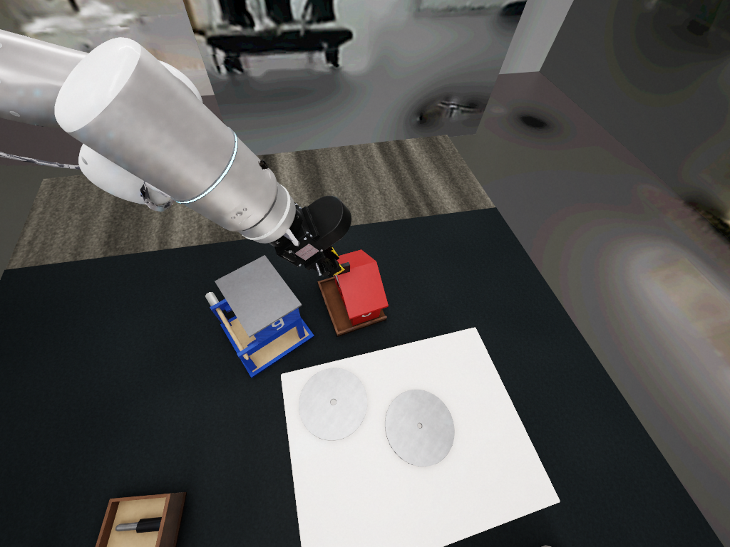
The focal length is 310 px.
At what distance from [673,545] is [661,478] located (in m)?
0.105

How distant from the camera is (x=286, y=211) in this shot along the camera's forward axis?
0.418m

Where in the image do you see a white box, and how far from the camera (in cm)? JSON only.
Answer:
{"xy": [496, 445], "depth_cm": 48.7}

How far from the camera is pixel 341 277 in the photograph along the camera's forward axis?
642 mm

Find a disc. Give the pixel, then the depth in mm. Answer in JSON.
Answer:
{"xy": [429, 411], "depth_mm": 504}

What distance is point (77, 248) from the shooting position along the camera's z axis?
0.815 metres

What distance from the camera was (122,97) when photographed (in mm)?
244

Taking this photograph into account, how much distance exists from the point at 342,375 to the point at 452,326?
0.339 m

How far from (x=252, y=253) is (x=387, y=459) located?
1.966 ft

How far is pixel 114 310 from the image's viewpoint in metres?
0.725

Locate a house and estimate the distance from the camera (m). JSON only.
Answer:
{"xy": [351, 297], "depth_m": 0.649}

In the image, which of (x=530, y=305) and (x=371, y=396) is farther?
(x=530, y=305)

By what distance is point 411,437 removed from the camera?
481 millimetres

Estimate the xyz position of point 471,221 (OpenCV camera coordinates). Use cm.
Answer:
(32.4, -15.9, 94.9)

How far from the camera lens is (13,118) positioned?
0.387 m

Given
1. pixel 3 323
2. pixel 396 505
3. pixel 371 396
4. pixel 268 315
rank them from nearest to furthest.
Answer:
1. pixel 396 505
2. pixel 371 396
3. pixel 268 315
4. pixel 3 323

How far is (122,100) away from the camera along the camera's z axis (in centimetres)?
24.4

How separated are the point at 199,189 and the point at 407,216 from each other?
0.697m

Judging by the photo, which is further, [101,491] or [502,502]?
[101,491]

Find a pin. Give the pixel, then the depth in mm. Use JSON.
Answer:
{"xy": [152, 523], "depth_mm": 505}

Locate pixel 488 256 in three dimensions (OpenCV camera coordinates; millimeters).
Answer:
(348, -49, 879)
